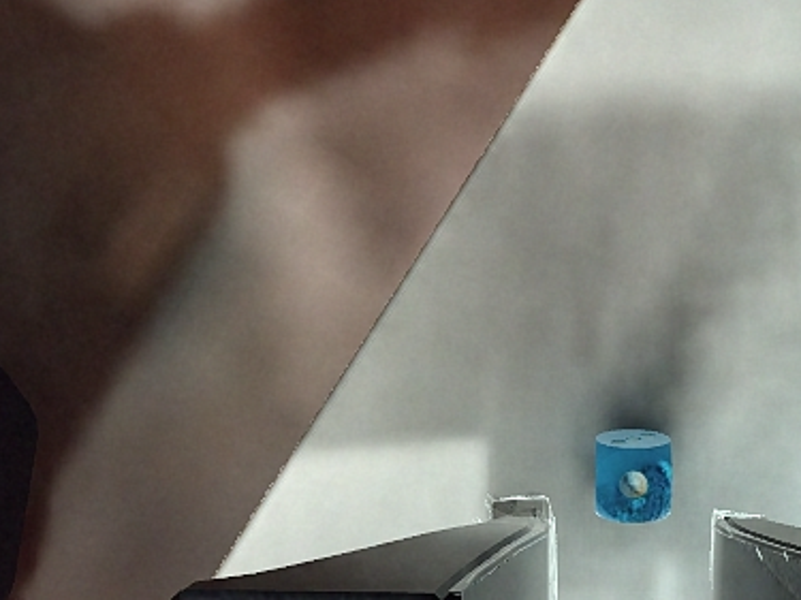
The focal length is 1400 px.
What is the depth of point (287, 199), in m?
0.986
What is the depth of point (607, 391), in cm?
23.9
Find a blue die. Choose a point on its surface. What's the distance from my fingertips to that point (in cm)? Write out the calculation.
Where the fingertips would meet: at (628, 544), depth ~ 21.2 cm
Blue die: at (633, 466), depth ~ 22.7 cm
Ahead = object depth - fingertip depth = 22.7 - 21.2 = 1.5 cm
Right of the fingertips ~ 0.1 cm
Down from the fingertips ~ -0.9 cm
Distance = sqrt(ahead**2 + right**2 + down**2) = sqrt(1.5**2 + 0.1**2 + (-0.9)**2) = 1.8 cm
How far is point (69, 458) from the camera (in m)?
1.004
